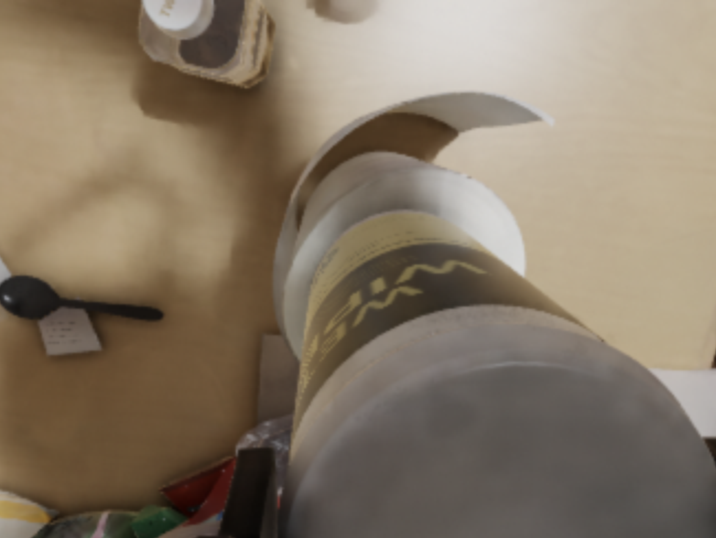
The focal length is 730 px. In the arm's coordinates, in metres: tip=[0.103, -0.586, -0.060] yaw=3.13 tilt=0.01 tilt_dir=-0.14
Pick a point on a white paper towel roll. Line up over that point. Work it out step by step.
White paper towel roll: at (476, 203)
Where the gripper would land: (463, 442)
Offset right in the image ≈ 0.034 m
Offset up in the image ≈ 0.036 m
Image right, in the arm's axes = (cos(yaw), sin(yaw)) = (cos(3.13), sin(3.13)) = (-1.000, 0.012)
Image up, in the arm's axes = (-sin(yaw), cos(yaw)) = (-0.012, -1.000)
Move = offset right × image right + offset up × image up = 0.034 × (-1.000, 0.012) + 0.036 × (-0.012, -1.000) = (-0.034, -0.036) m
Goal = tip + move = (0.103, -0.586) + (-0.034, -0.036) = (0.069, -0.622) m
Length of the move = √((-0.034)² + (-0.036)²) = 0.050 m
Already lined up (within 0.02 m)? 0.050 ≥ 0.02, so no
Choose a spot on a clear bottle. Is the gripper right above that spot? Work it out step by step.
Clear bottle: at (234, 31)
Where the gripper would land: (463, 442)
Offset right in the image ≈ -0.083 m
Offset up in the image ≈ 0.120 m
Image right, in the arm's axes = (cos(yaw), sin(yaw)) = (cos(3.13), sin(3.13)) = (-1.000, 0.012)
Image up, in the arm's axes = (-sin(yaw), cos(yaw)) = (-0.012, -1.000)
Move = offset right × image right + offset up × image up = -0.083 × (-1.000, 0.012) + 0.120 × (-0.012, -1.000) = (0.082, -0.121) m
Goal = tip + move = (0.103, -0.586) + (0.082, -0.121) = (0.185, -0.707) m
Length of the move = √(0.082² + (-0.121)²) = 0.146 m
Lined up (within 0.02 m)? 0.146 ≥ 0.02, so no
